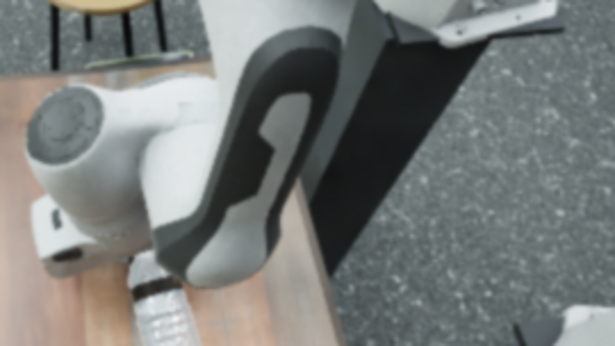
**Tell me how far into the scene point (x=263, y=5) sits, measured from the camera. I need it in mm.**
358 mm

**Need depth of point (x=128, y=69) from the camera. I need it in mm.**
892 mm

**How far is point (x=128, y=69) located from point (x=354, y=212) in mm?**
533 mm

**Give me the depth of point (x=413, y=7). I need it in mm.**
808 mm

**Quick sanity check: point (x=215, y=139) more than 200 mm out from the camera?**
Yes

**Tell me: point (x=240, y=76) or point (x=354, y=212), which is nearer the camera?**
Point (x=240, y=76)

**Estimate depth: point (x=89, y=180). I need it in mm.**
491 mm

